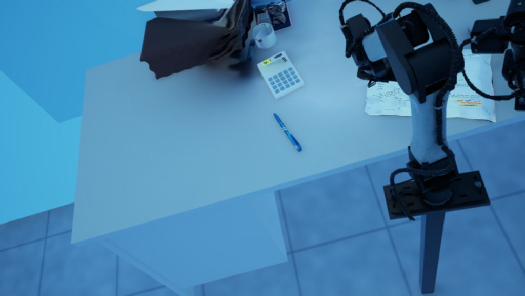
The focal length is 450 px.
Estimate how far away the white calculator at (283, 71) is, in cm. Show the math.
Real size ≈ 9.2 cm
Endpoints: (266, 82), (294, 66)
Size in pixels = √((294 - 266)² + (82 - 66)²) = 32 px
Distance = focal length · real size / size in pixels = 450 · 9.2 / 32 = 129.4 cm
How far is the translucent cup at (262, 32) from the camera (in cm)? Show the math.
Real size ≈ 8.1 cm
Endpoints: (260, 23), (268, 48)
Size in pixels = √((268 - 260)² + (48 - 23)²) = 26 px
Distance = focal length · real size / size in pixels = 450 · 8.1 / 26 = 140.2 cm
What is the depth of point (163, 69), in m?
1.435
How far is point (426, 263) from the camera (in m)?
1.332
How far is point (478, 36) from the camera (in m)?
0.933
